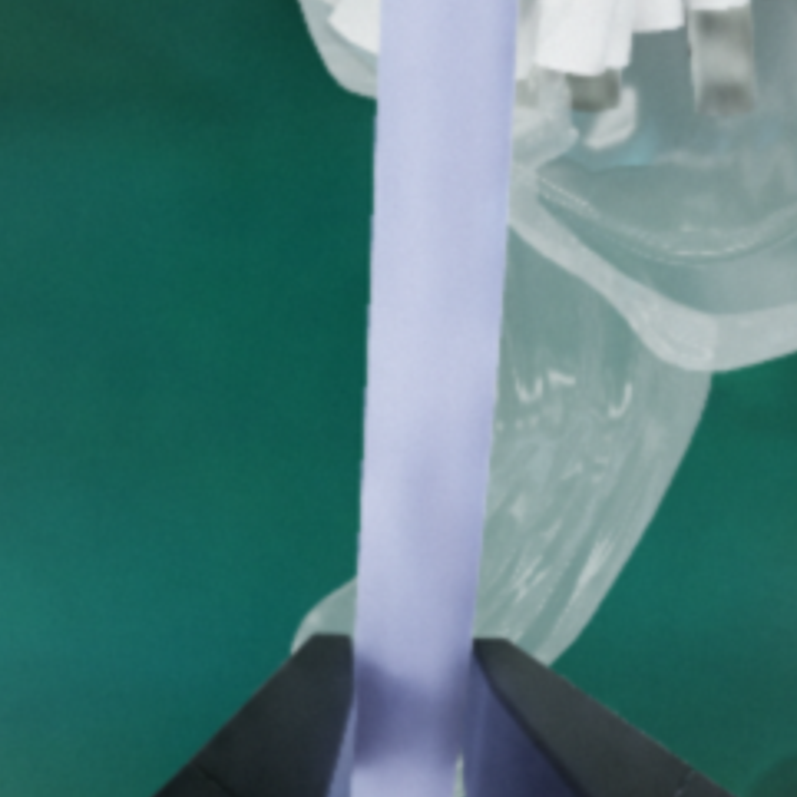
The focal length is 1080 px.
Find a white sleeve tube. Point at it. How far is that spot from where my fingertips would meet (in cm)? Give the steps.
Where the fingertips would meet: at (392, 683), depth ≈ 11.2 cm
White sleeve tube: at (458, 276), depth ≈ 8.6 cm
Ahead = object depth − fingertip depth = 8.6 − 11.2 = -2.6 cm
Right of the fingertips ≈ 0.3 cm
Down from the fingertips ≈ -3.6 cm
Straight-line distance = √(ahead² + right² + down²) = √((-2.6)² + 0.3² + (-3.6)²) = 4.5 cm
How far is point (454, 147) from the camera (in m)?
0.081
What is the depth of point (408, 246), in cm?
8.5
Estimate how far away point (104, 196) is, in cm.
22.5
